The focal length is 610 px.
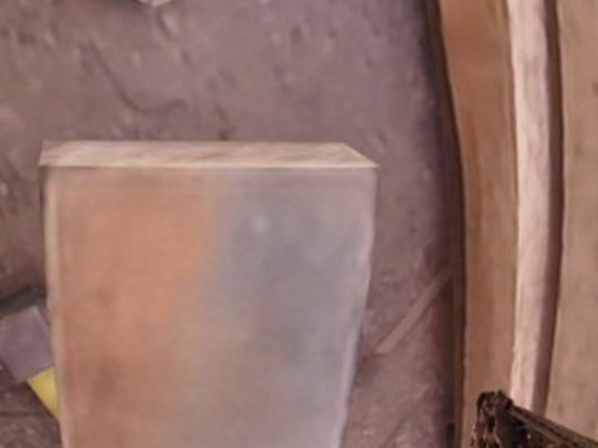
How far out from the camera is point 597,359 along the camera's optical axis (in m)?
0.286

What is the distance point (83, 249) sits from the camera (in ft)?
0.345

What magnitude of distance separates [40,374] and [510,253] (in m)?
0.218

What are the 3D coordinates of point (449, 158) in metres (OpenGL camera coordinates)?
(0.070, 0.029, -0.279)

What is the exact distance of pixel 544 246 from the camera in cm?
27.6

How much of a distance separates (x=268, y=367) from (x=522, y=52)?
0.166 m

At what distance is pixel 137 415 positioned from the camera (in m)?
0.119

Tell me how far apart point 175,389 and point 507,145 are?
0.587 ft

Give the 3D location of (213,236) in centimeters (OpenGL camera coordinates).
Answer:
(-1.5, -0.2, -10.9)

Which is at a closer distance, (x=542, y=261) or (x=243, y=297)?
(x=243, y=297)

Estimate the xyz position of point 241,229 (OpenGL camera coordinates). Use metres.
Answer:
(-0.010, -0.001, -0.110)

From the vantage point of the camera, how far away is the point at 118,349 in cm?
11.3

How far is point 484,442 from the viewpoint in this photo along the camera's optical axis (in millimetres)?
96

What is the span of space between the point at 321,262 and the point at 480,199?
0.581 feet

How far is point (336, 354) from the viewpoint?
0.401ft

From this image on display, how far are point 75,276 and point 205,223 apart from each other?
0.026 m

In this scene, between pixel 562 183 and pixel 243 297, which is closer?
pixel 243 297

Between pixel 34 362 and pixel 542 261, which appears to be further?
pixel 542 261

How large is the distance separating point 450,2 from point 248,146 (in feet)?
0.501

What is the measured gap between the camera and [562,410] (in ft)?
1.046

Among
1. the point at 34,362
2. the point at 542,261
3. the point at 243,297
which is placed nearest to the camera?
the point at 243,297

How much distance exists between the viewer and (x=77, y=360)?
0.112 metres

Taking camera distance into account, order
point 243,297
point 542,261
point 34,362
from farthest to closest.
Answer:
point 542,261 → point 34,362 → point 243,297
